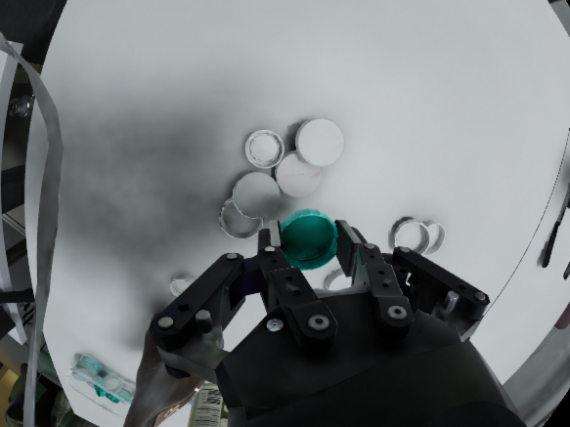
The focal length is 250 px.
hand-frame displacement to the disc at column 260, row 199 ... left by 31 millimetres / up by 9 millimetres / forward by 47 millimetres
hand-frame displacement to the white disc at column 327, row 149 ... right by 21 millimetres / up by 52 millimetres / forward by 43 millimetres
